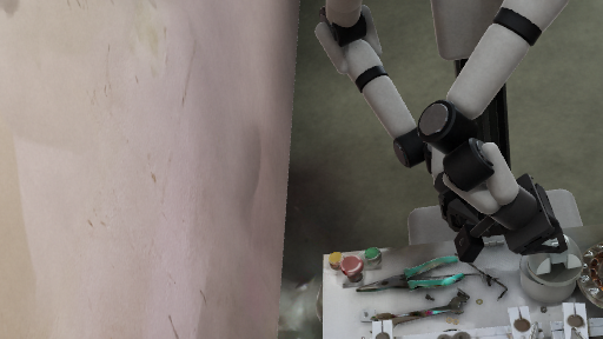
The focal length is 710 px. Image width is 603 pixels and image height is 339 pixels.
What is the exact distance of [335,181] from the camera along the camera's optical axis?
8.306 feet

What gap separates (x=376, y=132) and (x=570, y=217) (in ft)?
2.96

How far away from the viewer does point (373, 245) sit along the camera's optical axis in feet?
7.50

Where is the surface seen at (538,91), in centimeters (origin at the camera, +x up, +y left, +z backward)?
(28.8, -87.2, -259.8)

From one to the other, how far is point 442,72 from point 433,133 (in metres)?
1.94

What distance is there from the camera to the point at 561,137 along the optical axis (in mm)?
2413

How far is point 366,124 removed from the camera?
106.51 inches

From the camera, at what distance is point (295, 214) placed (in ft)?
8.10

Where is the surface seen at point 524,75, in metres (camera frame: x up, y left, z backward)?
(0.354, -0.845, -2.675)

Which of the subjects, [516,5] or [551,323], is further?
[551,323]

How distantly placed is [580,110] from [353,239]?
93.0cm

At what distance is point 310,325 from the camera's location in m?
2.13

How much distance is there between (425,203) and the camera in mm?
2358

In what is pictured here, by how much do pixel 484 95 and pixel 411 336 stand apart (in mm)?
375

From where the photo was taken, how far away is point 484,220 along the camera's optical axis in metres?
0.98

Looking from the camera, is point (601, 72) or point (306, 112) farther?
point (306, 112)

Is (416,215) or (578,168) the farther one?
(578,168)
